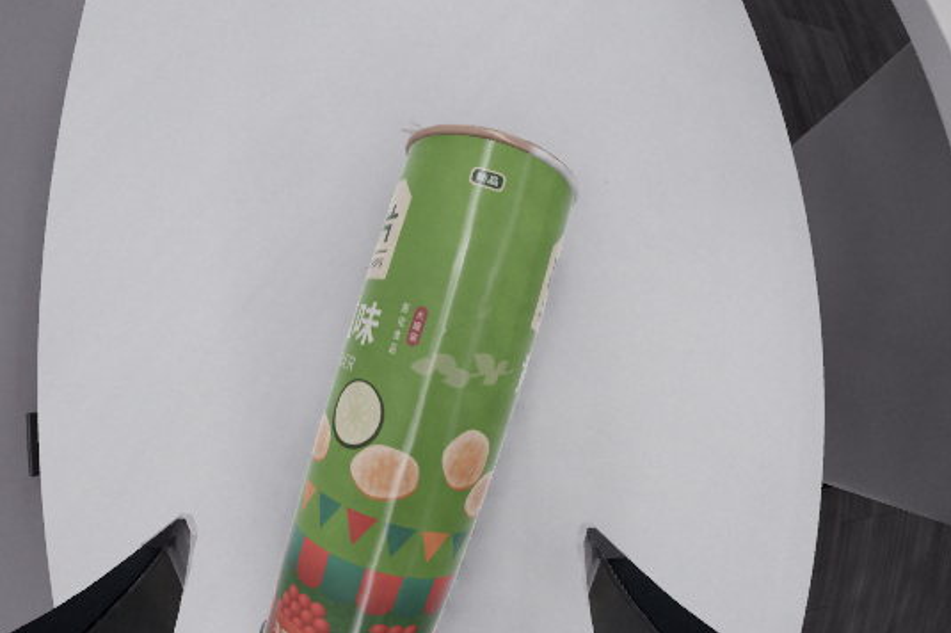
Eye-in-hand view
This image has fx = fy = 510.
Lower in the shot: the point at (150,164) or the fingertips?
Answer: The fingertips
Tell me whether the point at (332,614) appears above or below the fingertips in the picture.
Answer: Below
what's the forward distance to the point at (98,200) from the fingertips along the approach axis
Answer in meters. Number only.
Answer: 0.176
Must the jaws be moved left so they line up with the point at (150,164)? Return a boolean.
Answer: True
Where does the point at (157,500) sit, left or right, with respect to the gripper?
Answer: left
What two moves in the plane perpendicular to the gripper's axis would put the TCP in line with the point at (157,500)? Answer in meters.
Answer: left by 0.125, then down by 0.078
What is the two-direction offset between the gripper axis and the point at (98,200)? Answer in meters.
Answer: left by 0.174, then up by 0.065
